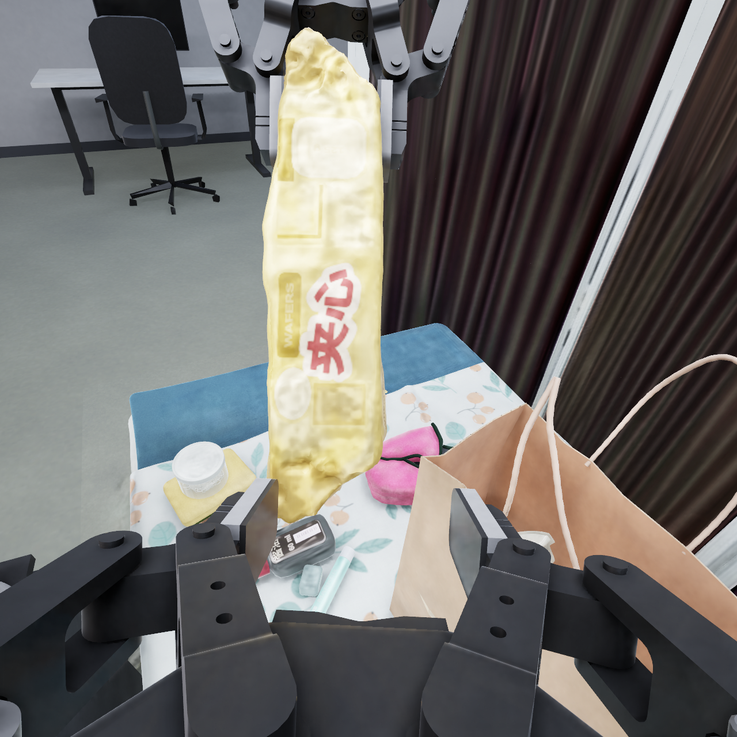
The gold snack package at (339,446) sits 6.7 inches from the camera.
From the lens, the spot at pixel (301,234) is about 7.0 inches away.
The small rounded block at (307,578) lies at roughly 18.9 inches from the camera.
